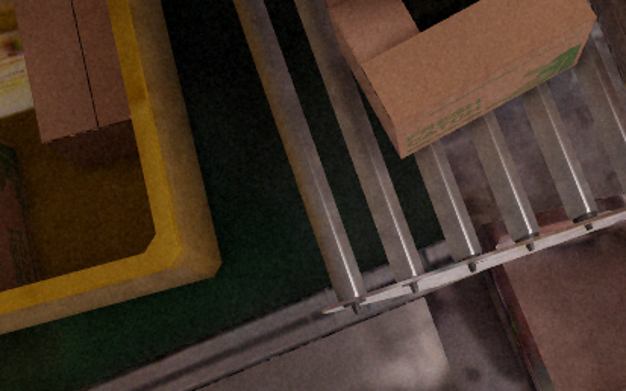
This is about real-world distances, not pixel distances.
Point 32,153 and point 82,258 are 13 cm apart.
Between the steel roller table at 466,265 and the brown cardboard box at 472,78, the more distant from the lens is the steel roller table.
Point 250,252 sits 105 cm from the camera.
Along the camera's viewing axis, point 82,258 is 107 cm out.
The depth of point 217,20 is 110 cm.
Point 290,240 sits 105 cm from the camera.
